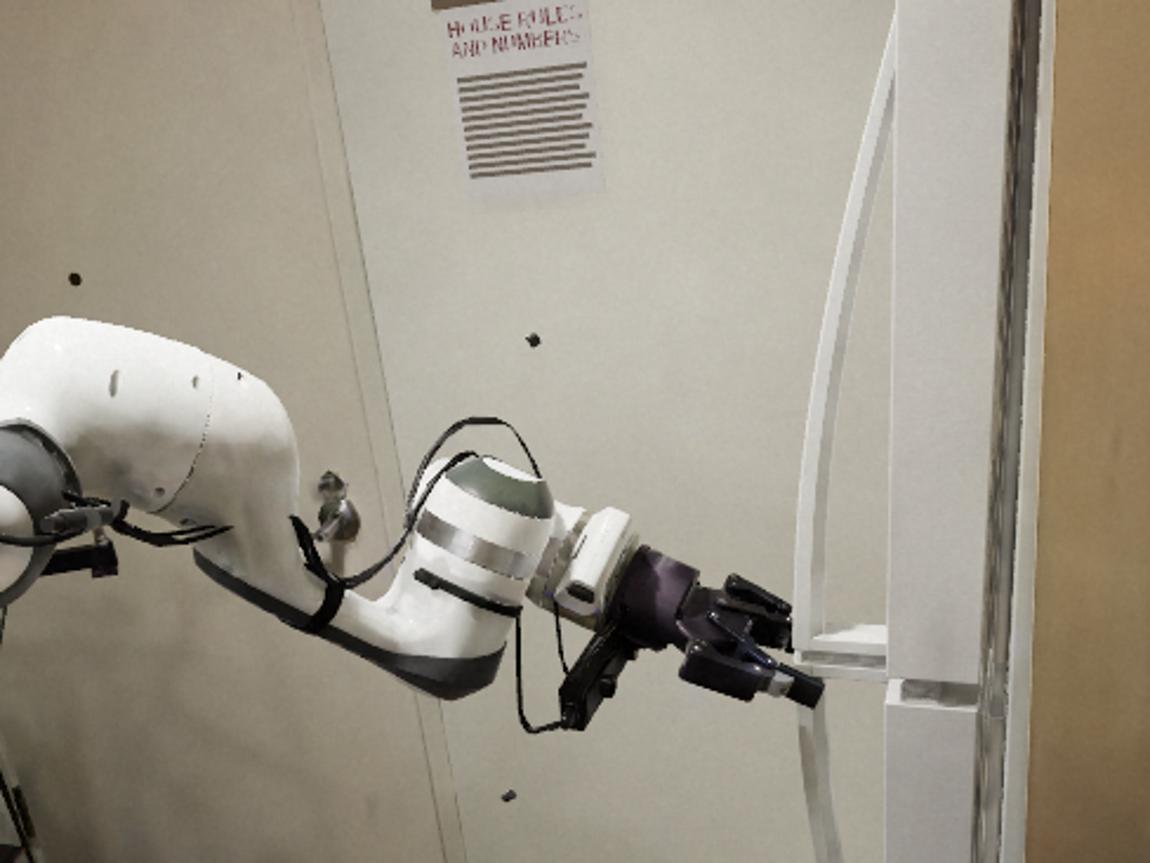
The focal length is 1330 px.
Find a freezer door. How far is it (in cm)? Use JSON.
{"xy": [939, 404], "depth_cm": 86.6}
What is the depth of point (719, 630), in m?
1.029
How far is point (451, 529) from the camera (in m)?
0.963
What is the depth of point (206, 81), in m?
1.857
